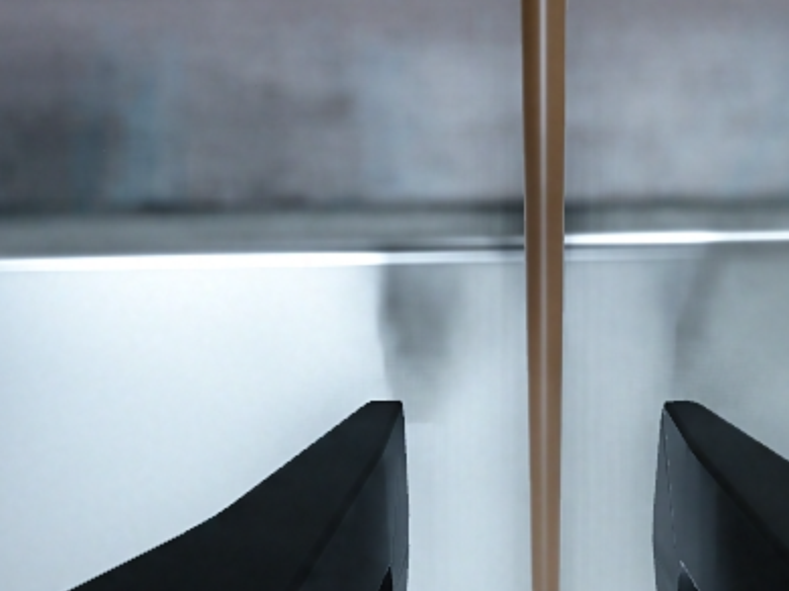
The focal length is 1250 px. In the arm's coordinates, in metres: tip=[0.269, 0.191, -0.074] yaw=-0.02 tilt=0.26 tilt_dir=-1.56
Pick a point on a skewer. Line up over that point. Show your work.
Skewer: pixel (545, 504)
Spot straight below the gripper: (531, 427)
Offset right in the image ≈ 0.001 m
Offset up in the image ≈ -0.010 m
Image right, in the arm's axes = (cos(yaw), sin(yaw)) = (cos(-0.02), sin(-0.02)) = (1.000, -0.020)
Image up, in the arm's axes = (-sin(yaw), cos(yaw)) = (0.020, 1.000)
Move = offset right × image right + offset up × image up = 0.001 × (1.000, -0.020) + (-0.010) × (0.020, 1.000) = (0.001, -0.010) m
New position = tip + move = (0.269, 0.191) + (0.001, -0.010) = (0.270, 0.181) m
Distance to move = √(0.001² + (-0.010)²) = 0.010 m
Lined up to begin with (within 0.02 m)? 0.010 < 0.02, so yes
